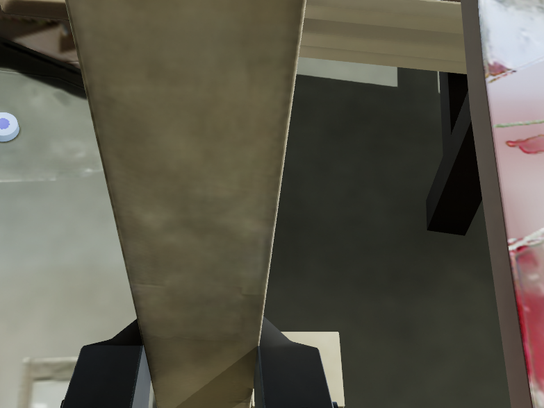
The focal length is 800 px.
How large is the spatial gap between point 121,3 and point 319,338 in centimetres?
14.9

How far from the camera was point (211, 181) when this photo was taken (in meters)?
0.109

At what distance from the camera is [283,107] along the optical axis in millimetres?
95

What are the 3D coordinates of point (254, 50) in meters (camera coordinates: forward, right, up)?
(0.086, -0.002, 0.016)

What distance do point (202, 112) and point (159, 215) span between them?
2.6 centimetres

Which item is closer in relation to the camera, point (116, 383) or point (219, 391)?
point (116, 383)

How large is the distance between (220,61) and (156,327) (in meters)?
0.081

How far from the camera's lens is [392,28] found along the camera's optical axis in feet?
2.660

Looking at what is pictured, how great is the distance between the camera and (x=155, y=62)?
87 millimetres

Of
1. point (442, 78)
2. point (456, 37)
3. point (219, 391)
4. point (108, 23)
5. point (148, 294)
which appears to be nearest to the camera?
point (108, 23)

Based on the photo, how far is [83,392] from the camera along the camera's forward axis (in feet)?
0.474

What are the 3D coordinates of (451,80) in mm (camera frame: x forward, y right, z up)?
(834, 183, 127)

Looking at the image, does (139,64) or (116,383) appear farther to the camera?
(116,383)

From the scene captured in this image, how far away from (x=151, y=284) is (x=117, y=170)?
0.037 meters

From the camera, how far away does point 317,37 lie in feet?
2.634

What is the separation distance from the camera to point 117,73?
0.289 ft

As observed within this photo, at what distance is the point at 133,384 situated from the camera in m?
0.148

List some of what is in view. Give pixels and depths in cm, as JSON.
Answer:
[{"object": "white bottle cap", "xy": [7, 129], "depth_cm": 85.3}]
